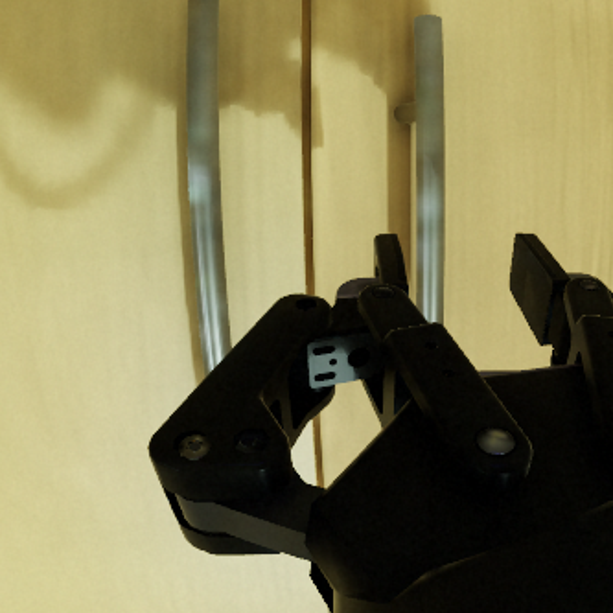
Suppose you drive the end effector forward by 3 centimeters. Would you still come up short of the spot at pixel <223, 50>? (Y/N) Y
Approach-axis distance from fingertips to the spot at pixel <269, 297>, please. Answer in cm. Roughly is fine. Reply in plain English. Around 4 centimeters to go.
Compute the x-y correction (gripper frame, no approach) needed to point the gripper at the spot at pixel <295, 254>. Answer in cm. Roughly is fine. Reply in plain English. In the tool frame, pointing the fingers straight at the spot at pixel <295, 254> calls for a shift of 6 centimeters to the left and 2 centimeters down.
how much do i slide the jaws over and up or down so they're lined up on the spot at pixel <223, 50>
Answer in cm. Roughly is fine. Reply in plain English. 9 centimeters to the left and 7 centimeters up, then it's aligned.
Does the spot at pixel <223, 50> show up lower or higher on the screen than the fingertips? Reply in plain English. In the photo, the spot at pixel <223, 50> appears higher than the fingertips.
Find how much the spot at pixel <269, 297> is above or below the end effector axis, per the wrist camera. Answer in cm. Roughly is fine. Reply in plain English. Go 4 centimeters down.
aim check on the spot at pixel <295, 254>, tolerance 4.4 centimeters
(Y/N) N
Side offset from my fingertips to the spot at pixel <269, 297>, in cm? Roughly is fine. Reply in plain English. For the spot at pixel <269, 297>: 7 centimeters to the left.
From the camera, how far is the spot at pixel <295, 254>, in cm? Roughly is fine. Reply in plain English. Close to 22 centimeters.
